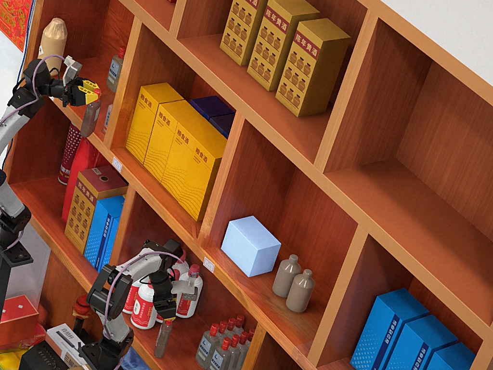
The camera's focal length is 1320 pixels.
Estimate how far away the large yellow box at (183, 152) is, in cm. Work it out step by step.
Physical size ≈ 24.3 cm
Edge pixels: (163, 185), (205, 119)
Size in the image = sqrt((205 - 163)^2 + (185 - 119)^2) = 78 px
Distance from the camera = focal length * physical size / size in the image = 1320 * 24.3 / 78 = 411.2 cm
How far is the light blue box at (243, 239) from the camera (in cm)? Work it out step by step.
Physical size ≈ 17.8 cm
Edge pixels: (228, 224), (272, 268)
Size in the image = sqrt((272 - 228)^2 + (268 - 224)^2) = 62 px
Distance from the camera = focal length * physical size / size in the image = 1320 * 17.8 / 62 = 379.0 cm
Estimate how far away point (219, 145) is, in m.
3.79
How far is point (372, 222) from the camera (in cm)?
319.2
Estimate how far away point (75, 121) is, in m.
4.16
